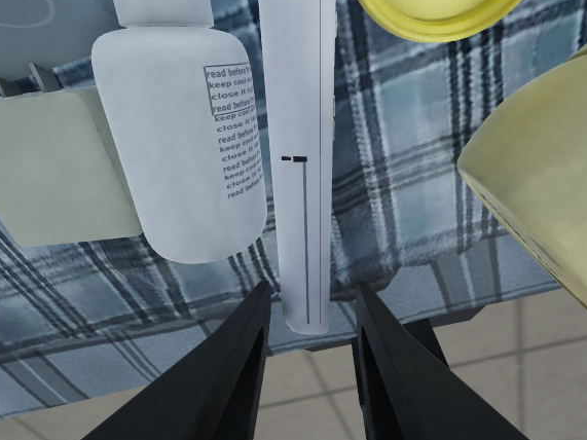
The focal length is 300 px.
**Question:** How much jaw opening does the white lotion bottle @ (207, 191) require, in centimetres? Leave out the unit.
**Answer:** 3.6

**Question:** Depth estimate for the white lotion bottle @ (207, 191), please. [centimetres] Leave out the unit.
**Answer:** 7.9

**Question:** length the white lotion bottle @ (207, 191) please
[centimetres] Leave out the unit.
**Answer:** 6.2

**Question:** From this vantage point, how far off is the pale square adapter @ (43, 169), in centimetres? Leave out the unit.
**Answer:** 9.2

